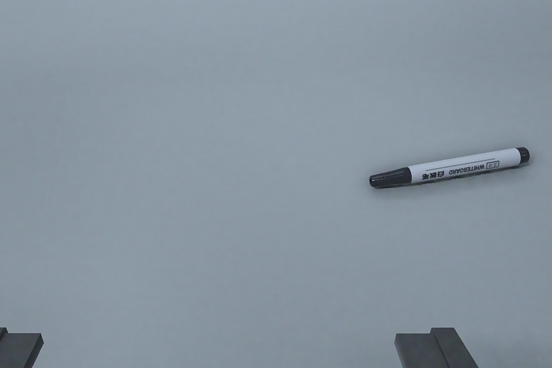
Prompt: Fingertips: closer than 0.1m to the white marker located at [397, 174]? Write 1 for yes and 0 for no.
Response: 0

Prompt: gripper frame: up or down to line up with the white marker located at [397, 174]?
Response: down

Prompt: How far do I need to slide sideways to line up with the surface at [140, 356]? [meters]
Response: 0.078m left

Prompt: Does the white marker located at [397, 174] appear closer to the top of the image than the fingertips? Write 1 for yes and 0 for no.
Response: 1

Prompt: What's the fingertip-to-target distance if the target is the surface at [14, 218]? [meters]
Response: 0.345m

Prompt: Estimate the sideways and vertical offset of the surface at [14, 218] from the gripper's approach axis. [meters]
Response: 0.193m left, then 0.134m down

